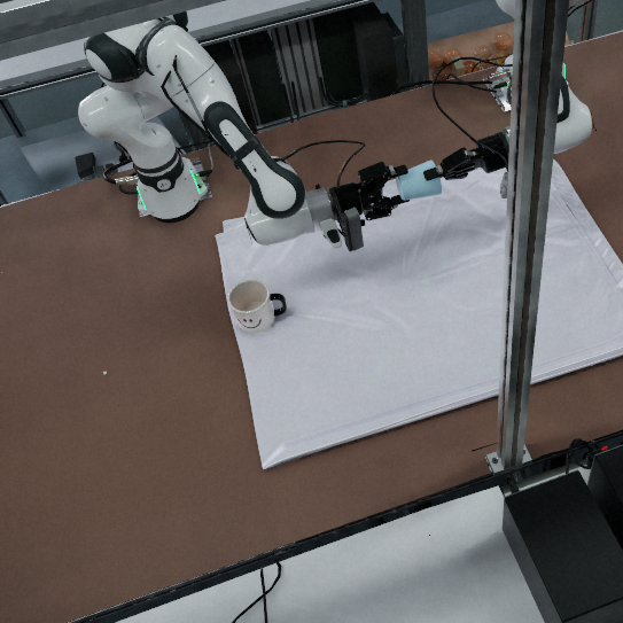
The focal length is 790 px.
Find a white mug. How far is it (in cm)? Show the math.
Position in the image: (255, 296)
Opposite edges: (237, 284), (272, 323)
Apparent size = sqrt((272 - 237)^2 + (323 - 284)^2) = 52 px
Physical size ≈ 12.1 cm
Distance from the camera = focal length * physical size / apparent size = 790 * 12.1 / 52 = 183.8 cm
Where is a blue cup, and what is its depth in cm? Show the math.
Position in the image: (412, 181)
Opposite edges: (413, 167), (423, 197)
Apparent size = sqrt((423 - 413)^2 + (197 - 167)^2) = 32 px
Physical size ≈ 6.7 cm
Distance from the camera = focal length * physical size / apparent size = 790 * 6.7 / 32 = 165.4 cm
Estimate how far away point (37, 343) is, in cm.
187.1
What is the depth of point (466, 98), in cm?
228.1
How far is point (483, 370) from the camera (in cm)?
169.2
